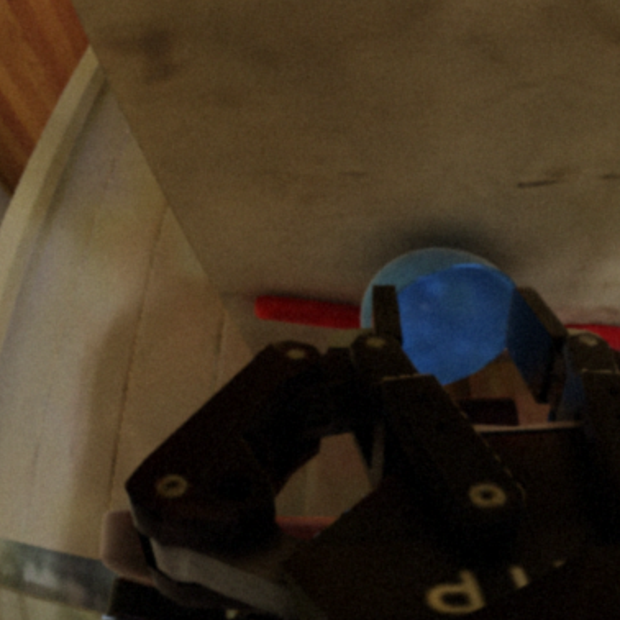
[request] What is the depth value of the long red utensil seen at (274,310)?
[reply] It's 0.276 meters away.
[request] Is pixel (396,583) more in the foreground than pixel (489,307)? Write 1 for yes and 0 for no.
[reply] 1
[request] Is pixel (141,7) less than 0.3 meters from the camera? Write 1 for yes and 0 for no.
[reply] 1
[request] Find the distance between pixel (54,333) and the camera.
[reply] Around 0.493 meters.
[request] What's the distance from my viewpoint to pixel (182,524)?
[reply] Around 0.076 meters.
